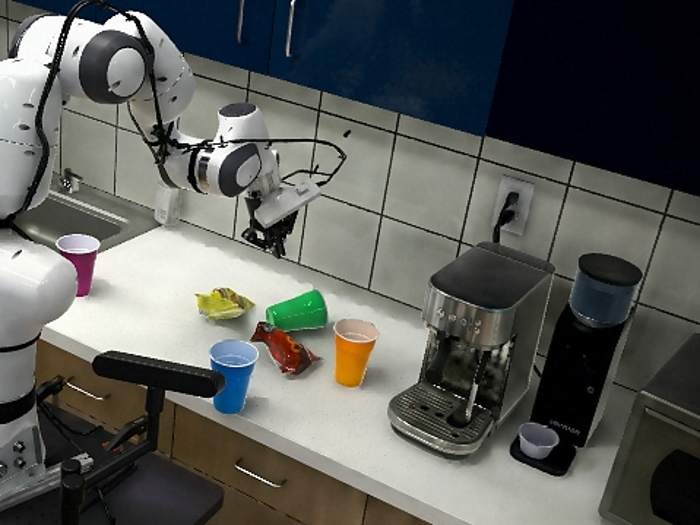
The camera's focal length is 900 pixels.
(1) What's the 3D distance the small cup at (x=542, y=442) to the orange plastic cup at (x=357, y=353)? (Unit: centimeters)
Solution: 39 cm or so.
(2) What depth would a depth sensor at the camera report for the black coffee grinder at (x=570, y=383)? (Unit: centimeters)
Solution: Roughly 171 cm from the viewpoint.
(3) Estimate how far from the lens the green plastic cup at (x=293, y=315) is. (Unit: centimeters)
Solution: Approximately 195 cm.
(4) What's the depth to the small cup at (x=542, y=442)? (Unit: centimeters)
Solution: Depth: 171 cm.
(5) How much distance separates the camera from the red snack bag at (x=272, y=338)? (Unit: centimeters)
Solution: Close to 181 cm.
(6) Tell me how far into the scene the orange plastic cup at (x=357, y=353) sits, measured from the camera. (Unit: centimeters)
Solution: Approximately 178 cm.
